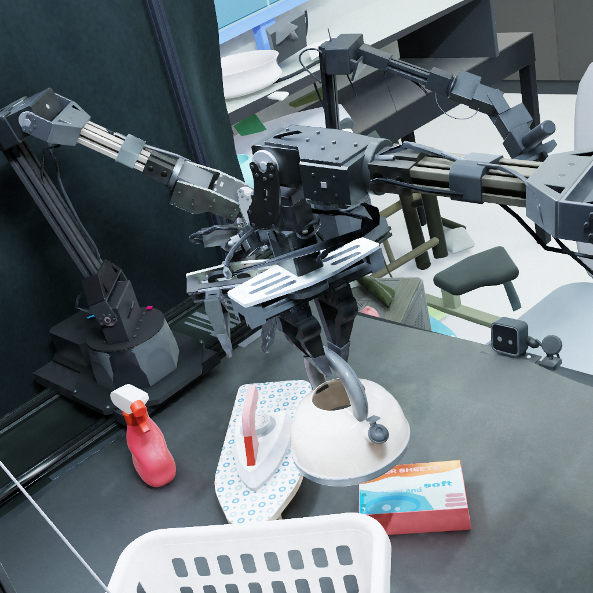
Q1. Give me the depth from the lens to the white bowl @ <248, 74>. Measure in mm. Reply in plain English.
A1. 1944 millimetres from the camera.

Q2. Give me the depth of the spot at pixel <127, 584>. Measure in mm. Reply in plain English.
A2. 840 millimetres from the camera.

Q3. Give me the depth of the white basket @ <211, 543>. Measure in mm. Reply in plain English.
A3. 865 millimetres from the camera.

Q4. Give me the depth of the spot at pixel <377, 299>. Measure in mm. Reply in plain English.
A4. 1807 millimetres from the camera.

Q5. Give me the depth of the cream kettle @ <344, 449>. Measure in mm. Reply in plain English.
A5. 831 millimetres from the camera.

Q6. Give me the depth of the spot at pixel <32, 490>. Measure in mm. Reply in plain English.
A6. 1185 millimetres from the camera.

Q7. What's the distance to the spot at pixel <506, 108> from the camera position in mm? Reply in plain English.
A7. The spot at pixel <506, 108> sits about 1393 millimetres away.

